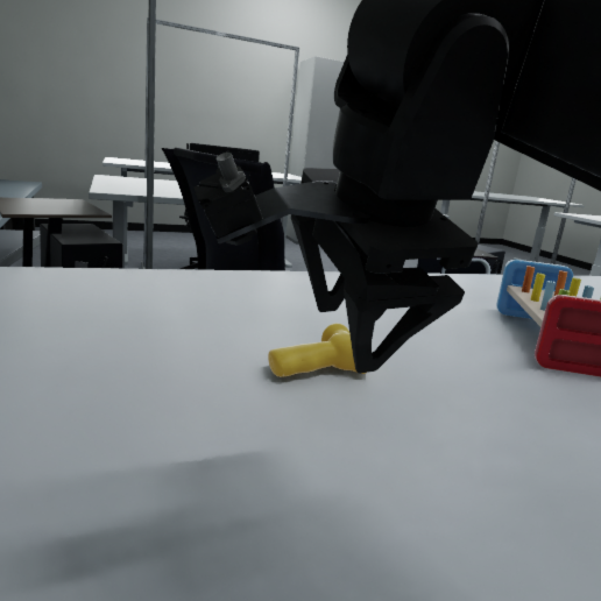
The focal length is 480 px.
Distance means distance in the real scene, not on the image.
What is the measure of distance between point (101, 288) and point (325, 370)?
1.283 feet

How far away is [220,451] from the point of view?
14.93 inches

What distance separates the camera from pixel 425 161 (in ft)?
0.73

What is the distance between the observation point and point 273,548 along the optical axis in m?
0.29

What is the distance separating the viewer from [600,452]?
0.43 metres

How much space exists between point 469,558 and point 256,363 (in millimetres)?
294

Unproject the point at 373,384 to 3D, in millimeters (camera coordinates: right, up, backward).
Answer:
(77, -90, -514)

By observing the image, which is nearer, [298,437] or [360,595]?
[360,595]

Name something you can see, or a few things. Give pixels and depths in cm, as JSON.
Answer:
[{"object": "yellow toy hammer", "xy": [331, 352], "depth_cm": 52.3}]

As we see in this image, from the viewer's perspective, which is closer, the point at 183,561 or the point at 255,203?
the point at 255,203

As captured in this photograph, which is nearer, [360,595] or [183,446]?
[360,595]

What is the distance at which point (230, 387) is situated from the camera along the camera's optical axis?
0.48 meters

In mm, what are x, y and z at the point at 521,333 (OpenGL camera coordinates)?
(335, -50, -729)

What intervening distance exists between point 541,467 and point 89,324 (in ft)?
1.67

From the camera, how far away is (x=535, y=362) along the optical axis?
621 millimetres

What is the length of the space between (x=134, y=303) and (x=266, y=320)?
0.613ft

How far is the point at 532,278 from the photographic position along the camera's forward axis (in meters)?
0.79

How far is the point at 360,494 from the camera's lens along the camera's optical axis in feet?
1.14
